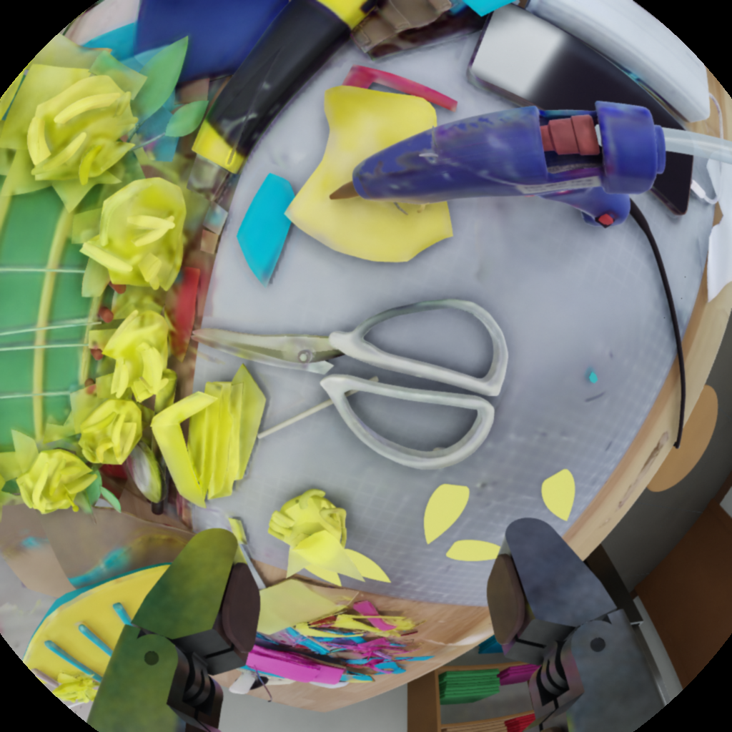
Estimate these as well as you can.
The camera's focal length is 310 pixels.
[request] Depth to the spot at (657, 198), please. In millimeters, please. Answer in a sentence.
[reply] It's roughly 109 millimeters from the lens.
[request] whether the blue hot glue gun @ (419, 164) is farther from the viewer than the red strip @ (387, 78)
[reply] no
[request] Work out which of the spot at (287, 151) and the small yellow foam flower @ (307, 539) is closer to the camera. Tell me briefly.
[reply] The spot at (287, 151), I think.
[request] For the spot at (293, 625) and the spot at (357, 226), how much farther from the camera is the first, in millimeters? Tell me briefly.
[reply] Looks like 111 millimeters.
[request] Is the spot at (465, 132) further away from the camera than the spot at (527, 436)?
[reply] no
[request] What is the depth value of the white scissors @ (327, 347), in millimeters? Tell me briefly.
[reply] 153 millimeters from the camera.
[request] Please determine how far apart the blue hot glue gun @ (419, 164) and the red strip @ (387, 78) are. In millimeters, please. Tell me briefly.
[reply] Around 83 millimeters.
